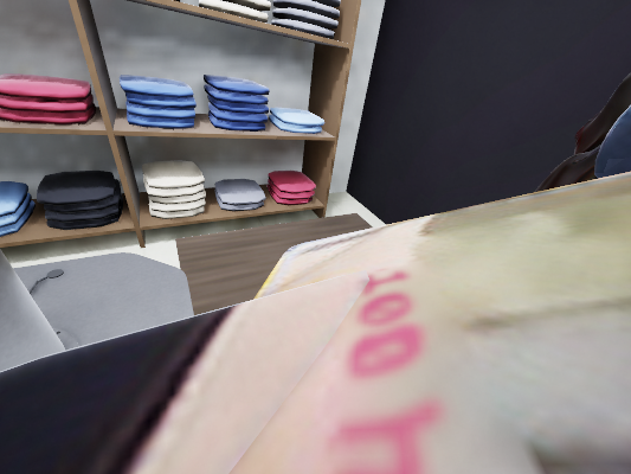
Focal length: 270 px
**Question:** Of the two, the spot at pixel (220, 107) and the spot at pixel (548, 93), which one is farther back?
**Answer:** The spot at pixel (220, 107) is the farther one.

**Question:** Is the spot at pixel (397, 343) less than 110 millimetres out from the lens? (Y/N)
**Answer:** Y

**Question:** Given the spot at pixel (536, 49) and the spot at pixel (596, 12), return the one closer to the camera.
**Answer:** The spot at pixel (596, 12) is nearer.

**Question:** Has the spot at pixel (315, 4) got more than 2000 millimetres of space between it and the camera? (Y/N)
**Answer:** N

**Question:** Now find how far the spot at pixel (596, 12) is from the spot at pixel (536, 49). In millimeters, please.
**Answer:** Around 169 millimetres.

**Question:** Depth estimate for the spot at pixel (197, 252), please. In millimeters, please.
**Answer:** I'd estimate 1114 millimetres.

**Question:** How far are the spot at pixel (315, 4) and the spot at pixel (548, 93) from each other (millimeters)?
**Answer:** Just about 998 millimetres.

